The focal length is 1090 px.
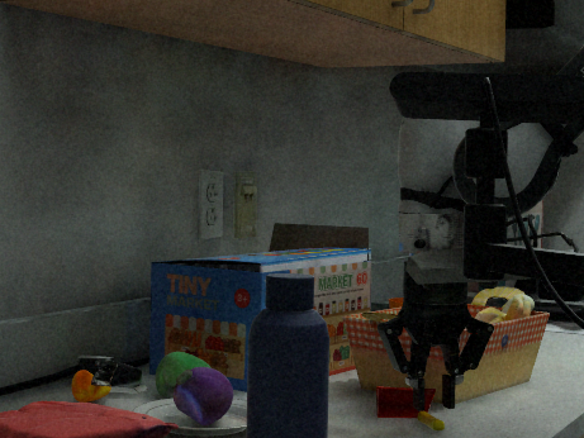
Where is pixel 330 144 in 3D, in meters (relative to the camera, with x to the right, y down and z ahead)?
(0.076, -0.149, 2.184)

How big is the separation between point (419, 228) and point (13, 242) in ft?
1.721

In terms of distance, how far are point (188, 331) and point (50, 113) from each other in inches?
13.82

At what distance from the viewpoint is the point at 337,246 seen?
168.5 cm

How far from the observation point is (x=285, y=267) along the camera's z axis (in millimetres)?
1475

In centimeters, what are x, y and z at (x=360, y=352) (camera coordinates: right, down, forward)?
(9.1, 17.8, 146.6)

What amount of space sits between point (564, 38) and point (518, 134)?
1.063m

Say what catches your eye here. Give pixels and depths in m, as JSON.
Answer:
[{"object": "blue water bottle", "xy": [284, 428], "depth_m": 0.949}]

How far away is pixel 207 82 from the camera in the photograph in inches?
69.79

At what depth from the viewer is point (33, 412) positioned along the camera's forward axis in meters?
1.171

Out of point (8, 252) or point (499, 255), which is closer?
point (499, 255)

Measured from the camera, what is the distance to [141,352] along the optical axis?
1.611m

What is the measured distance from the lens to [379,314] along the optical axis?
4.561 feet

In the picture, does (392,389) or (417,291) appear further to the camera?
(392,389)

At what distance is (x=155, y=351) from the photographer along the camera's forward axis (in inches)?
60.40

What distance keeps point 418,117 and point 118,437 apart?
1.424 ft

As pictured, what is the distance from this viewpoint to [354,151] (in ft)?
7.502

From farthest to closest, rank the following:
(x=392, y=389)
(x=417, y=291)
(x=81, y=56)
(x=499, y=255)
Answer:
(x=81, y=56) → (x=392, y=389) → (x=417, y=291) → (x=499, y=255)
